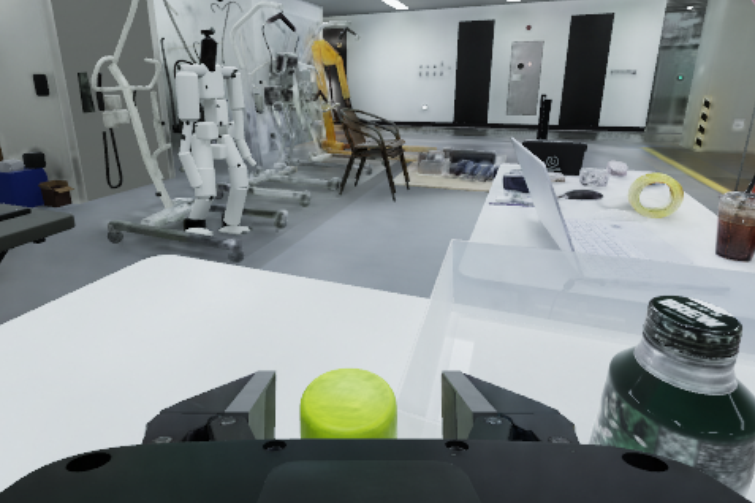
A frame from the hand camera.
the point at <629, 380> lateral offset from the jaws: 14 centimeters to the right
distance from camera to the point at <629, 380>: 22 centimeters
